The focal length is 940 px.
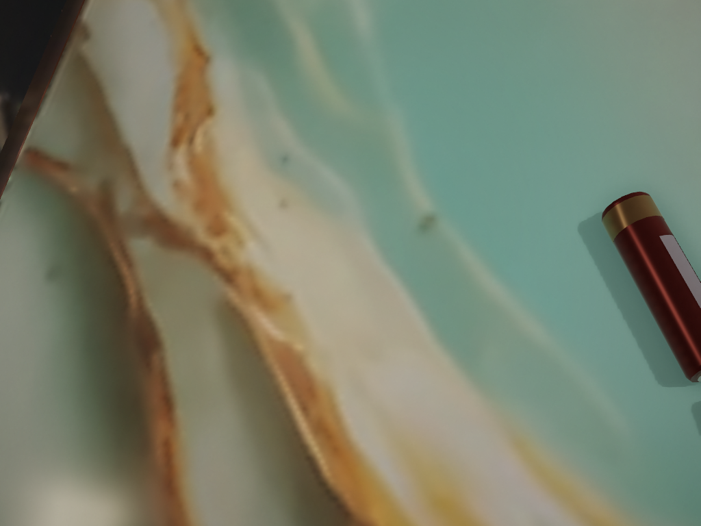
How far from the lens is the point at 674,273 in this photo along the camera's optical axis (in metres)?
0.228

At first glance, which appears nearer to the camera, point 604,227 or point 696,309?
point 696,309

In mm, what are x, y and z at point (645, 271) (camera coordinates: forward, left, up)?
(232, -72, -2)

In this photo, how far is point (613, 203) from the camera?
24.1 cm

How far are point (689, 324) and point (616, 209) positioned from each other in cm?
3.5

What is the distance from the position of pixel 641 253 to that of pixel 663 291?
1.1 centimetres

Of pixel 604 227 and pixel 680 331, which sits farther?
pixel 604 227

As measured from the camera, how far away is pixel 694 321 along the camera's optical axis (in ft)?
0.729

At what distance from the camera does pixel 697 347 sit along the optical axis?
22.0cm

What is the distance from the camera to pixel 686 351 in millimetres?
222

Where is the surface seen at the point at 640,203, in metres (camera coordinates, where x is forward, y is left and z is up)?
(0.238, -0.073, 0.015)

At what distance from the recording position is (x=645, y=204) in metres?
0.238

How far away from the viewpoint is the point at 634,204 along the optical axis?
0.238 metres

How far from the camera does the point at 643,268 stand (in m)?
0.232

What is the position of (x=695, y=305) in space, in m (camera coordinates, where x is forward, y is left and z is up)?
(0.224, -0.082, -0.010)

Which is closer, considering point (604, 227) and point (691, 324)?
point (691, 324)

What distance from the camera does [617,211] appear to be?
0.784 feet
